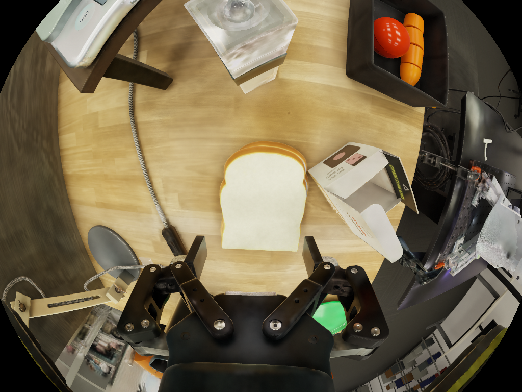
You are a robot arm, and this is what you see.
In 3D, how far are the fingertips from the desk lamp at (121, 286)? 32.5 cm
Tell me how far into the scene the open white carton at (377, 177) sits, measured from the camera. 21.9 cm
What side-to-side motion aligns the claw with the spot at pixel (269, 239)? right by 1.7 cm
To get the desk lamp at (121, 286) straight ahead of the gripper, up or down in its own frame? down
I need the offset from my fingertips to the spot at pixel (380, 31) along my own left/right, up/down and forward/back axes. right by 14.5 cm, then up by 22.8 cm, then forward by 5.0 cm
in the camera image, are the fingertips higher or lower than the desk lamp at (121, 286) higher
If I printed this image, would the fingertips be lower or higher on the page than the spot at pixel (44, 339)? higher
